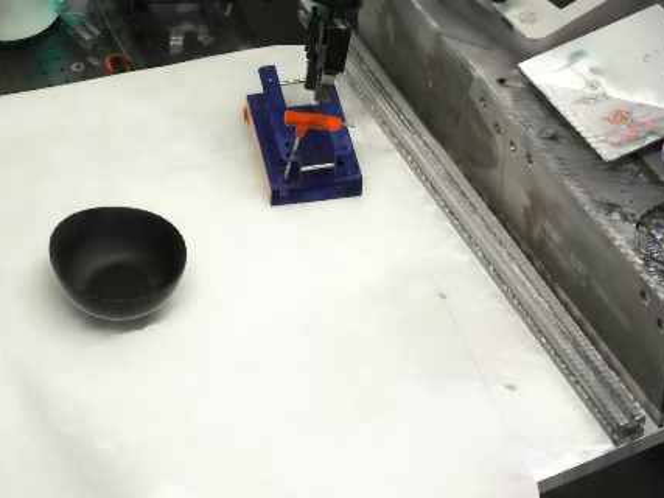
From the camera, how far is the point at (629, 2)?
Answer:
Approx. 3.42m.
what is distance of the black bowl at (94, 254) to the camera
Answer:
Approx. 3.35m.
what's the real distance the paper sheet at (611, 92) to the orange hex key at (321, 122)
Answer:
Approx. 0.37m.
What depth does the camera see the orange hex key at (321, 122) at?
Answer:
Approx. 3.35m.
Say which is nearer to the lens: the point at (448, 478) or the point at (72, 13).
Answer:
The point at (448, 478).
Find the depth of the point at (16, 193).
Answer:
Approx. 3.45m.
